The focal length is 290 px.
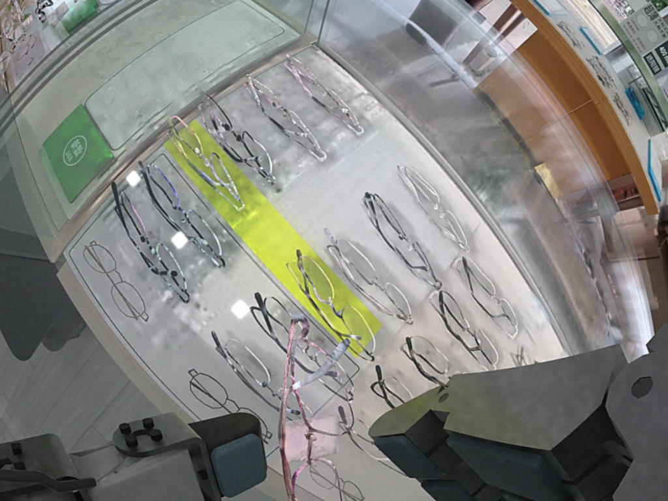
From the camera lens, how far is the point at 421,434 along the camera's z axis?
72 mm

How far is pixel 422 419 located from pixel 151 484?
0.082 meters

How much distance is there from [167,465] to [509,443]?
0.084 m

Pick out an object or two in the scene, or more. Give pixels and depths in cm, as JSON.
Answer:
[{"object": "rose gold eyeglasses", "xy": [317, 474], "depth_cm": 11.5}]

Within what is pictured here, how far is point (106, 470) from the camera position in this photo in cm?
4.2

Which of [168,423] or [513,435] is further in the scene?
[168,423]

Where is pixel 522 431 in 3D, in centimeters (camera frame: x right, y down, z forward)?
(3.4, 3.3, 3.7)

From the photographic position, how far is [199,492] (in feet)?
0.200

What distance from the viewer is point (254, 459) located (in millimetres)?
75

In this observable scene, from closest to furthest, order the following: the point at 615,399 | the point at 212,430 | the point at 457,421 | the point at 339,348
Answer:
1. the point at 615,399
2. the point at 457,421
3. the point at 212,430
4. the point at 339,348

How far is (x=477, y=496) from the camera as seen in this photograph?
0.067m

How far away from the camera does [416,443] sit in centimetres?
7.2

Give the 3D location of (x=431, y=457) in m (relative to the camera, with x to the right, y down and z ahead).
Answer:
(0.030, 0.064, 0.070)

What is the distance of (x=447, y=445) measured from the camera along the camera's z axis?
7.1 centimetres

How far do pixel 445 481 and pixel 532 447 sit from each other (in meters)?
0.065

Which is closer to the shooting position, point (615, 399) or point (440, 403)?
point (615, 399)

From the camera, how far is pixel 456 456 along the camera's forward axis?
7.0 centimetres
